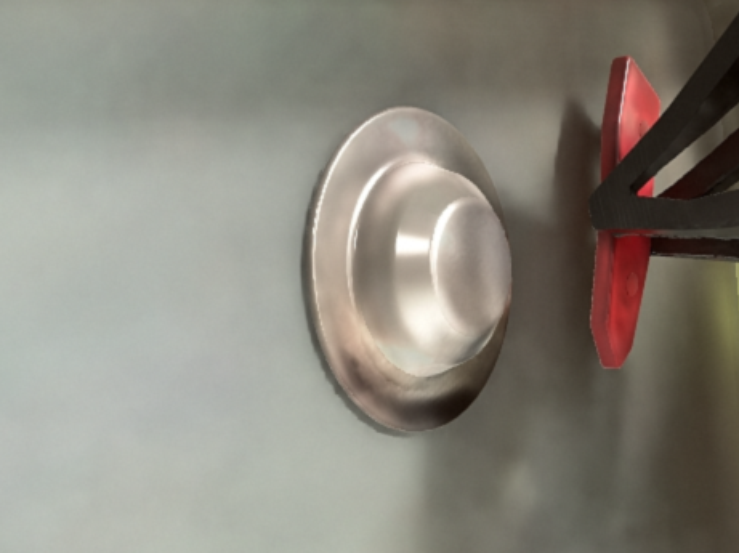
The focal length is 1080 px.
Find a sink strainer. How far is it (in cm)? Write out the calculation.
Location: (411, 185)
Endpoints: (408, 106), (408, 432)
Apparent size = 432 − 106 = 326 px
Physical size ≈ 8.6 cm
Distance from the camera = focal length × physical size / apparent size = 1080 × 8.6 / 326 = 28.5 cm
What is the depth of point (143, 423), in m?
0.221
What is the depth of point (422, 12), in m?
0.295
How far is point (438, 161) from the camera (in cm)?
29.5
